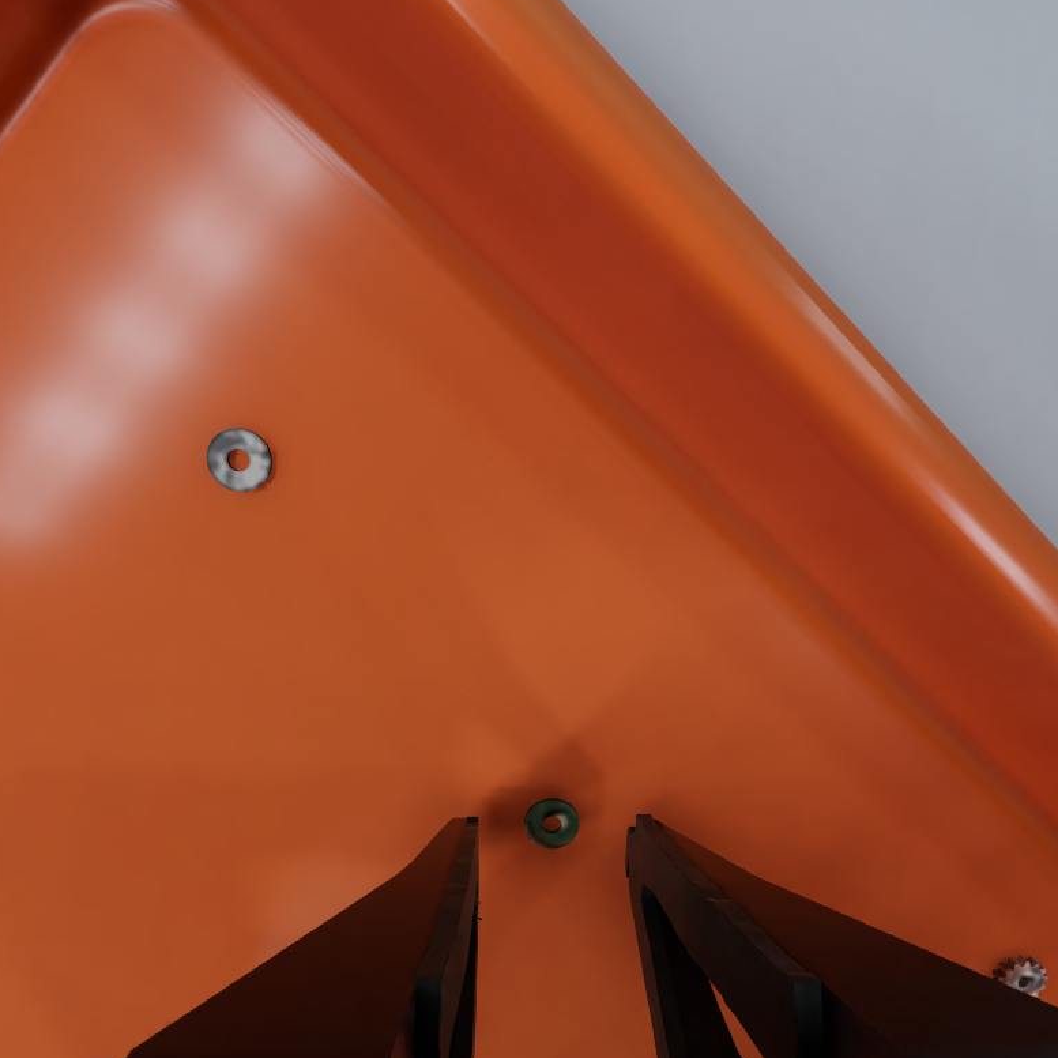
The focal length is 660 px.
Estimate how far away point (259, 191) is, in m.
0.110
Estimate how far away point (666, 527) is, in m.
0.124
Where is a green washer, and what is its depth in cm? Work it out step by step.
Pixel: (567, 817)
Edges: (524, 823), (579, 823)
Size in the image = 579 − 524 = 55 px
Physical size ≈ 1.1 cm
Distance from the camera = focal length × physical size ÷ size in the image = 660 × 1.1 ÷ 55 = 13.2 cm
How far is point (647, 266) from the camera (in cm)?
7.8
